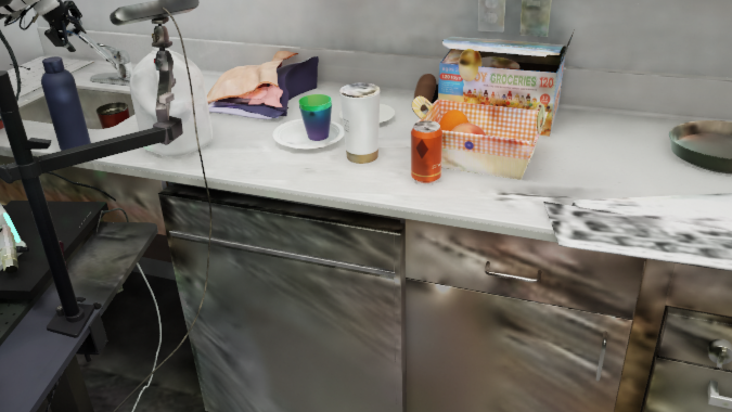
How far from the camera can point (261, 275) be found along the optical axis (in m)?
1.578

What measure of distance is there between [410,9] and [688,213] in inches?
35.32

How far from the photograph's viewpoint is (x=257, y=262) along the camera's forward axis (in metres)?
1.562

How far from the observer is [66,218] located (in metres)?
1.518

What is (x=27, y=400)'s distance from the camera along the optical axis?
1.104m

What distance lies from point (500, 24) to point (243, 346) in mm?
1056

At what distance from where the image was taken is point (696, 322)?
4.083 ft

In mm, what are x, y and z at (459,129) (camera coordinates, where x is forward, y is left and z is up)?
(1457, -202, 165)

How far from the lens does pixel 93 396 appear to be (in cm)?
213.3

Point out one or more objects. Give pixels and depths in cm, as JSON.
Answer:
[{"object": "round shallow pan", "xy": [703, 149], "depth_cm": 151.7}, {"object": "patterned rectangular sheet", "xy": [713, 252], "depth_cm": 117.2}, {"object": "dark cloth", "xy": [303, 82], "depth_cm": 191.4}, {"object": "white cup", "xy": [360, 144], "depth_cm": 149.6}]

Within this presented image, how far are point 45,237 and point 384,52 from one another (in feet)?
3.467

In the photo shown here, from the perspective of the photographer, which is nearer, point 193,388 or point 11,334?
point 11,334

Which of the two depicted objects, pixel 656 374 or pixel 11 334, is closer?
pixel 11 334

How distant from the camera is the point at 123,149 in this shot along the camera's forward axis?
119.8 centimetres

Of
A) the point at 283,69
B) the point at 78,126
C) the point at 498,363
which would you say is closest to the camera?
the point at 498,363

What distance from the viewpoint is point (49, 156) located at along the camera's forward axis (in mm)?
1132

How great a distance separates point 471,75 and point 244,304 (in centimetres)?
77.4

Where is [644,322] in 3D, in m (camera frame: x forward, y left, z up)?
(1.309, -0.541, -0.226)
